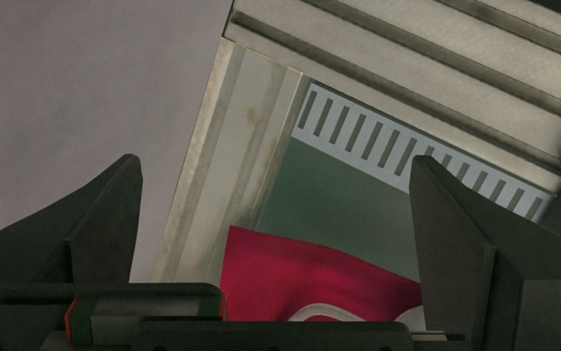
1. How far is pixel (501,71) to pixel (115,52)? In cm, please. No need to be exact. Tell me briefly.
Pixel (115,52) lies at a distance from pixel (501,71) of about 21 centimeters.
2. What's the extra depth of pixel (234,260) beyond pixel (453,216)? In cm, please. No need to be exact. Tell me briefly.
The depth gap between pixel (453,216) and the farther pixel (234,260) is 26 centimeters.
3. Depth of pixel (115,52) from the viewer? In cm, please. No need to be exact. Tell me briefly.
The distance from the camera to pixel (115,52) is 30 centimeters.
